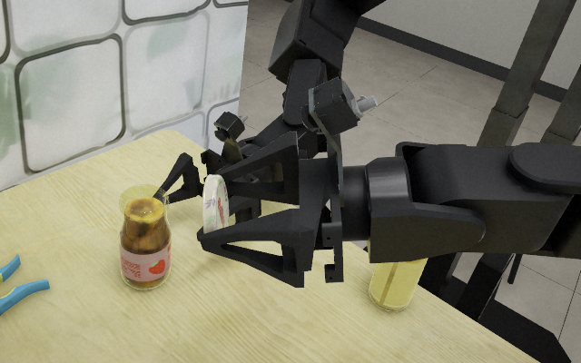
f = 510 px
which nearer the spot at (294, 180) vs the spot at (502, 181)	the spot at (502, 181)
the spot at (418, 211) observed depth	34.1 centimeters
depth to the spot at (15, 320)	58.1 centimeters
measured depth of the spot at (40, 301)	60.6 centimeters
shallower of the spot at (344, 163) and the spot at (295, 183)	the spot at (295, 183)
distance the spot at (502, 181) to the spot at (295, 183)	15.6 centimeters
